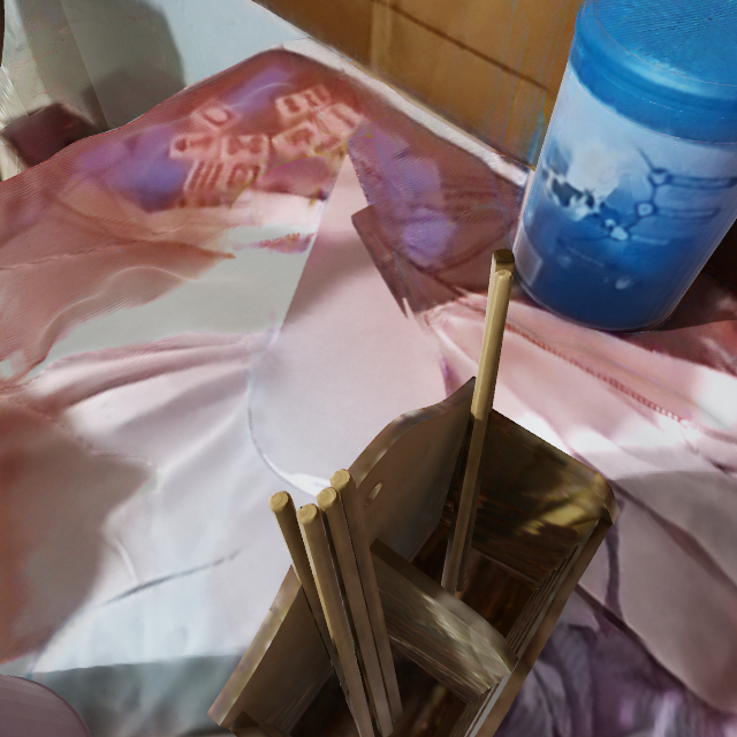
Query: Estimate the camera's range to the wooden chopstick at (450, 569). Tell me briefly.
Result: Roughly 27.8 centimeters.
Query: the depth at the blue canister at (612, 189)? Tell me briefly.
Result: The blue canister at (612, 189) sits about 33.4 centimeters away.
Query: Give an estimate of the distance between the wooden chopstick at (450, 569) and the blue canister at (612, 189). Tell me briefly.
Result: Looks like 21.8 centimeters.
Query: How far is the point at (654, 181) from me, looking through this camera? Tell me briefly.
Result: I'd say 31.9 centimeters.
Query: What's the distance to the point at (502, 282) from the camera position? Tell me briefly.
Result: It's 17.5 centimeters away.
Query: how far away is the point at (453, 722) from the camera in this shot
Tell me briefly.
Result: Estimated at 29.2 centimeters.
Query: If I'm looking through this camera, how far away is the point at (667, 174)? Tell me briefly.
Result: It's 31.3 centimeters away.
